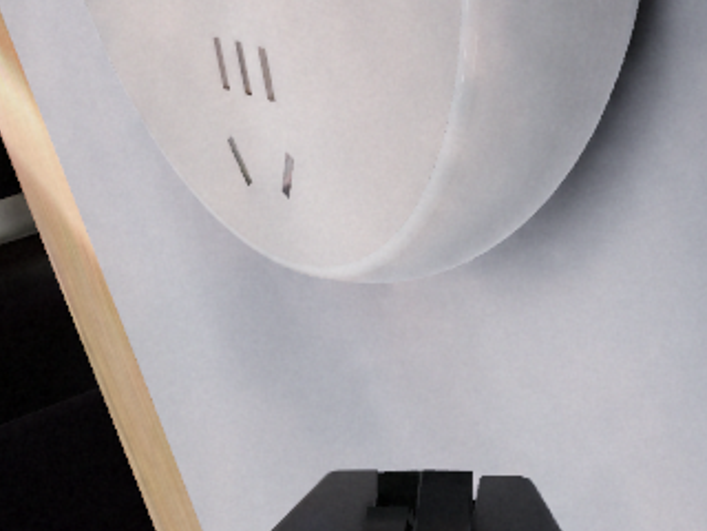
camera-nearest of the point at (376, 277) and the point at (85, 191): the point at (376, 277)
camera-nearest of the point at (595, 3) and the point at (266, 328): the point at (595, 3)
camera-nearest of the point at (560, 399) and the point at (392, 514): the point at (392, 514)
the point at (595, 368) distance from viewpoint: 22.1 centimeters
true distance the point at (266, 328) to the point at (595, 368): 10.5 centimeters
